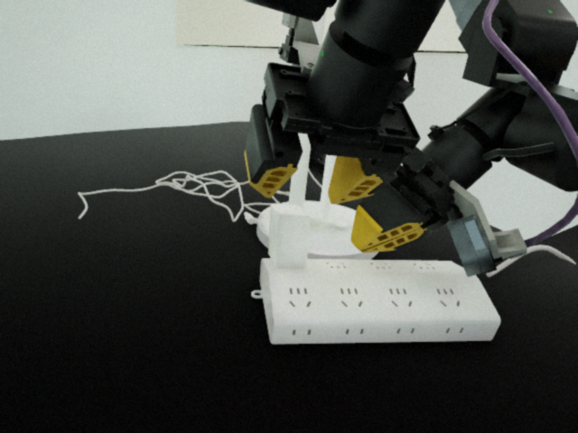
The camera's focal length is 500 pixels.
longest side of the white power strip located at column 305, row 315	0.205 metres
the white plug adapter depth value	0.448 metres
the white power strip located at column 305, row 315 z-depth	0.407 metres
